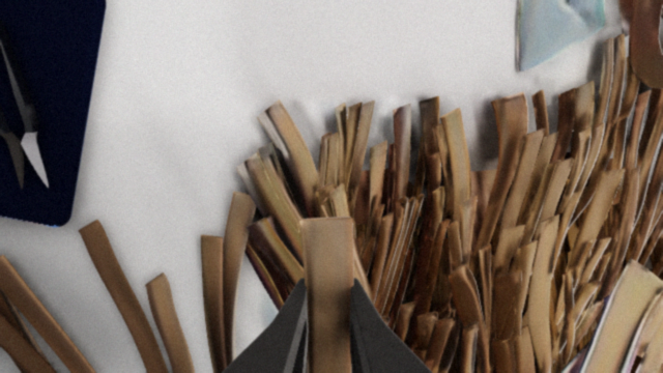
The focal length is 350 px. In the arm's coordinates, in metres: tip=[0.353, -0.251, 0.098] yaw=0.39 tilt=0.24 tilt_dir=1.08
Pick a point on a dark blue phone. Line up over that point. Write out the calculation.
Dark blue phone: pixel (61, 89)
Where the gripper would land: (296, 178)
Gap right in the image ≈ -0.145 m
Gap up in the image ≈ 0.067 m
Image right, in the arm's axes = (cos(yaw), sin(yaw)) = (cos(0.39), sin(0.39)) = (0.925, 0.380)
Image up, in the arm's axes = (-sin(yaw), cos(yaw)) = (-0.380, 0.925)
Move = gap right * image right + gap up * image up = -0.145 * (0.925, 0.380) + 0.067 * (-0.380, 0.925) = (-0.160, 0.007) m
Target = tip + move = (0.353, -0.251) + (-0.160, 0.007) = (0.193, -0.244) m
Length of the move = sqrt((-0.160)^2 + 0.007^2) = 0.160 m
Lined up before moving (within 0.02 m)? 0.160 >= 0.02, so no
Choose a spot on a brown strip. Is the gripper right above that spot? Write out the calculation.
Brown strip: pixel (175, 341)
Where the gripper would land: (296, 178)
Gap right in the image ≈ -0.110 m
Gap up in the image ≈ -0.150 m
Image right, in the arm's axes = (cos(yaw), sin(yaw)) = (cos(0.39), sin(0.39)) = (0.925, 0.380)
Image up, in the arm's axes = (-sin(yaw), cos(yaw)) = (-0.380, 0.925)
Move = gap right * image right + gap up * image up = -0.110 * (0.925, 0.380) + (-0.150) * (-0.380, 0.925) = (-0.045, -0.181) m
Target = tip + move = (0.353, -0.251) + (-0.045, -0.181) = (0.308, -0.432) m
Length of the move = sqrt((-0.045)^2 + (-0.181)^2) = 0.187 m
Lined up (within 0.02 m)? 0.187 >= 0.02, so no
